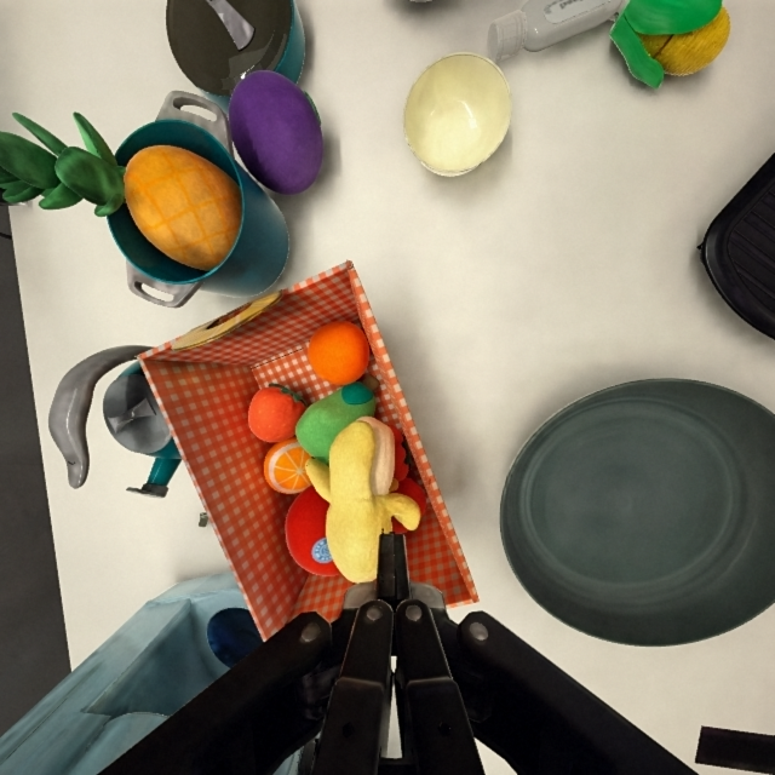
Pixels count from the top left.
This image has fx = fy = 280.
If I wanted my jaws lined up with the red toy fruit at (274, 407), how far would I slide sideways? [inches]
Answer: left: 4.0
what sideways move puts the gripper in line with the orange toy pineapple at (197, 200)? [inches]
Answer: left: 5.5
Ignoring left-right and up-down, how far ahead of the fingers along the gripper's axis is the small cream bowl at (446, 118)? [inches] Number only.
Answer: 6.0
Vertically, in the gripper's view, how far is the orange toy pineapple at (197, 200) from the jaws' center line? [inches]
Answer: up: 8.0
